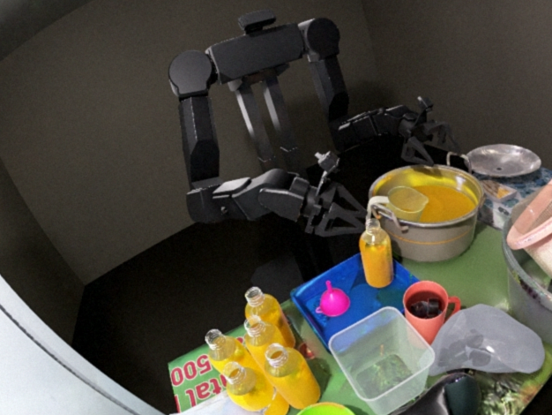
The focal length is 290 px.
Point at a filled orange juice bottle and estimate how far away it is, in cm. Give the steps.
Pixel: (376, 237)
Endpoints: (361, 254), (391, 251)
Size in the image = √((391 − 361)² + (254 − 251)²) = 30 px
True size ≈ 6.0 cm
Distance = focal length × true size ÷ size in the image = 290 × 6.0 ÷ 30 = 58.0 cm
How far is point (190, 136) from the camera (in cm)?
68.6
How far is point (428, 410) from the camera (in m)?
0.24
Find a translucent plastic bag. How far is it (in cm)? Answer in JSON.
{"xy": [486, 334], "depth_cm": 31.6}
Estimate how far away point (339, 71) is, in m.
0.82
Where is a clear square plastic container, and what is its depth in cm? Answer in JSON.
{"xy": [363, 354], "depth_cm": 46.8}
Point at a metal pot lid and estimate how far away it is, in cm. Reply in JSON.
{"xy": [491, 162], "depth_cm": 83.7}
